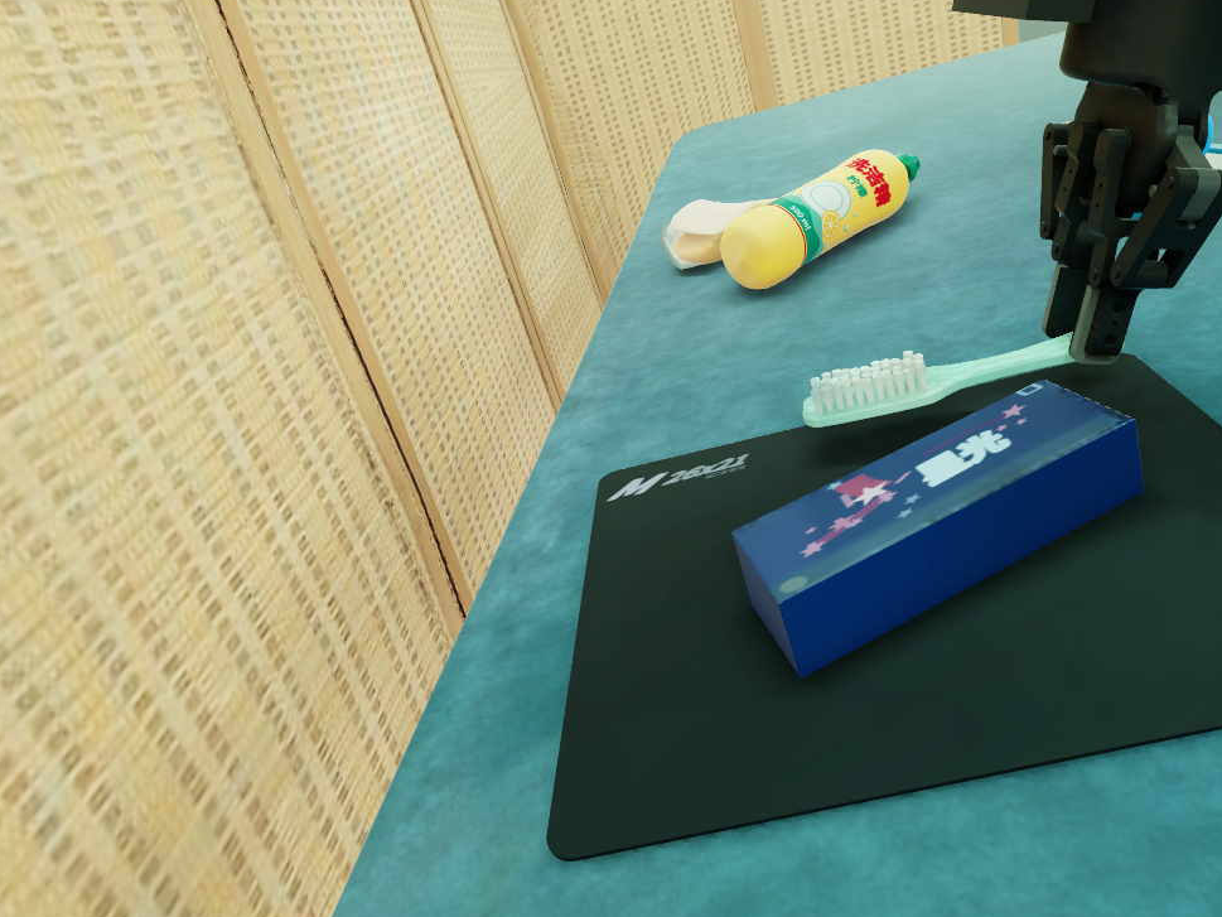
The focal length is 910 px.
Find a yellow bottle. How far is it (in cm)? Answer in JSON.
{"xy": [810, 211], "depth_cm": 70.5}
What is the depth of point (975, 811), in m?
0.273
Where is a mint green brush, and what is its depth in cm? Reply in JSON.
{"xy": [878, 401], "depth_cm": 45.2}
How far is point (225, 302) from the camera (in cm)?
49.3
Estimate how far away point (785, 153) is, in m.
1.122
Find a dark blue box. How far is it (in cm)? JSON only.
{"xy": [1008, 487], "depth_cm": 35.0}
